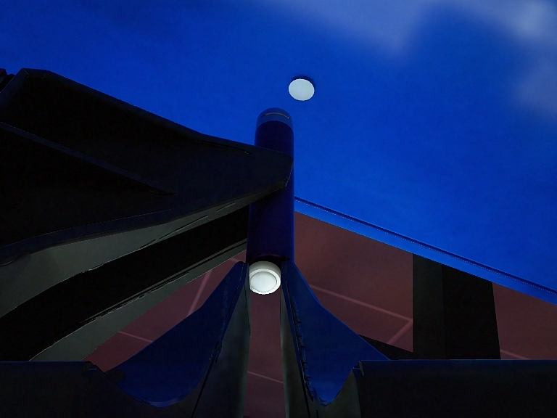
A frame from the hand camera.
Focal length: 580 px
The white round disc seen at (270, 281) lies at roughly 14.9 centimeters from the camera.
The small white disc seen at (302, 92) lies at roughly 27.2 centimeters from the camera.
The surface at (282, 117) lies at roughly 18.6 centimeters from the camera.
